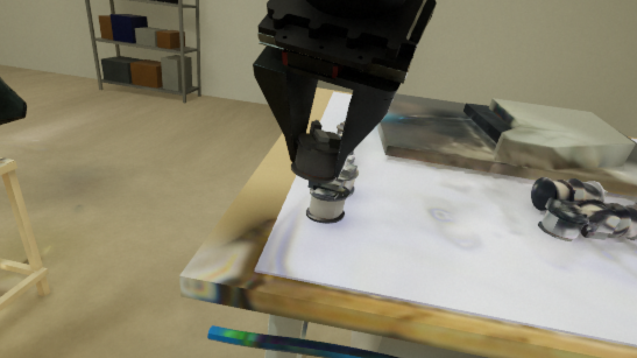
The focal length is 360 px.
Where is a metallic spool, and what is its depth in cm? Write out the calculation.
Location: (318, 148)
Opposite edges: (311, 181), (322, 129)
Size in the image = √((322 - 311)² + (181 - 129)²) = 53 px
Actual size ≈ 3.7 cm
Distance = focal length × actual size / size in the image = 360 × 3.7 / 53 = 25.1 cm
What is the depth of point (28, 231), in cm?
119.1
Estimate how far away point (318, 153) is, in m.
0.237
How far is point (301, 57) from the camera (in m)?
0.184
